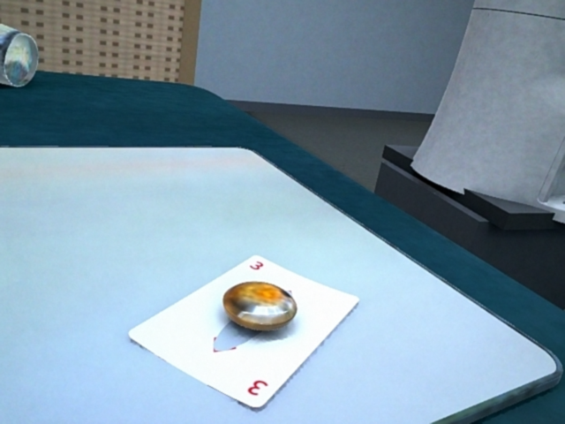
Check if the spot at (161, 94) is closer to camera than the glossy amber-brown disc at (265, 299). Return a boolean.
false
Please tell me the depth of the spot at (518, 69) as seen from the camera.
15.0 inches
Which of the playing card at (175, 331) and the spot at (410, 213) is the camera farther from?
the spot at (410, 213)
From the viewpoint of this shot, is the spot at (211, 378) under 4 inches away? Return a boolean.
false
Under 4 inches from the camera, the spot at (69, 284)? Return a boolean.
false
